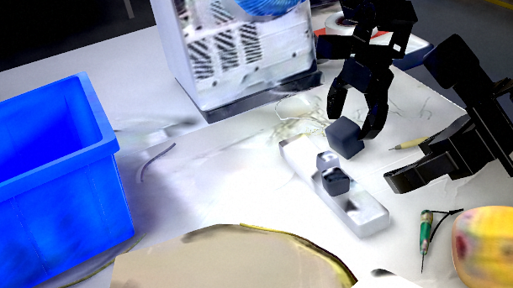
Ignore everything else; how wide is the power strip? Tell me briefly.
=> Around 0.065 metres across.
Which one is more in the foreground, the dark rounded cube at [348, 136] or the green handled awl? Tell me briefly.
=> The green handled awl is closest.
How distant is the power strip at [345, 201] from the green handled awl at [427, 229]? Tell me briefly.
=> Around 0.139 metres, point to point.
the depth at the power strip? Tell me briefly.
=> 0.962 metres from the camera.
